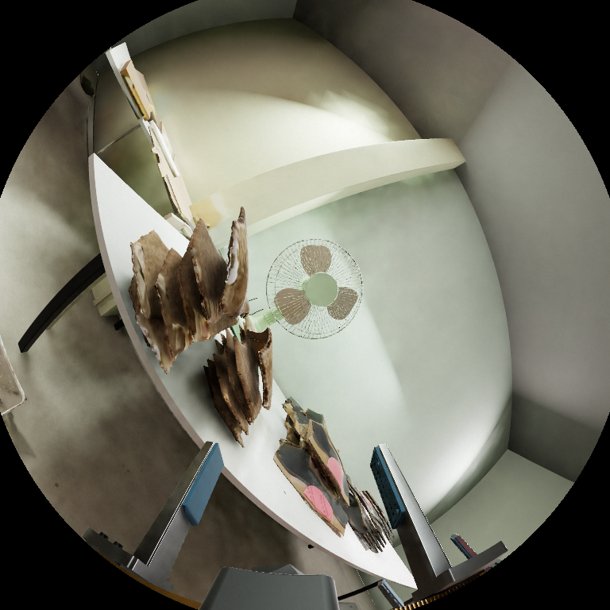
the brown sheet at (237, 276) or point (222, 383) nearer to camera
The brown sheet at (237, 276)
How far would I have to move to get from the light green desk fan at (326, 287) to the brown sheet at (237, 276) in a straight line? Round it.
0.68 m
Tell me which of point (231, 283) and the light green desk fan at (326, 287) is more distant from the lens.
The light green desk fan at (326, 287)
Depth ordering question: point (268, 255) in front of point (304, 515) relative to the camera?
No
